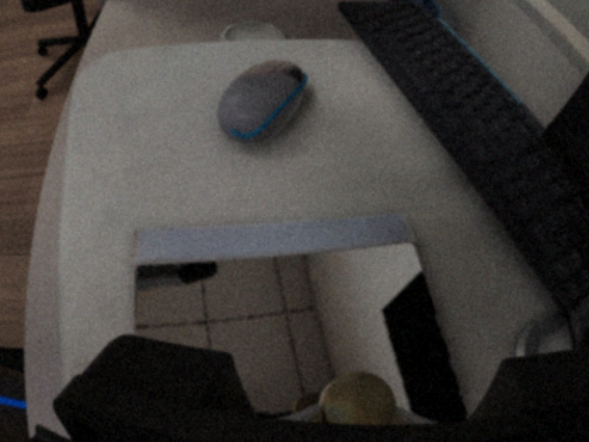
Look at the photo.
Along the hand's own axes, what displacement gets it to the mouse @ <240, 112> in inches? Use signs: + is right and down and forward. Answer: [-3.7, -4.2, 6.9]
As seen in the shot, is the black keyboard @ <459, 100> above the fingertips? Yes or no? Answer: Yes.
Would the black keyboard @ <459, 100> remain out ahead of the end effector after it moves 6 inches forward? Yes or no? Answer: Yes.
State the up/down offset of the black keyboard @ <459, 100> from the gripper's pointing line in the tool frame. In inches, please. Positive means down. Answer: -4.5
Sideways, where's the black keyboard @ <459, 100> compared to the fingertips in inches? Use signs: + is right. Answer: 4.0
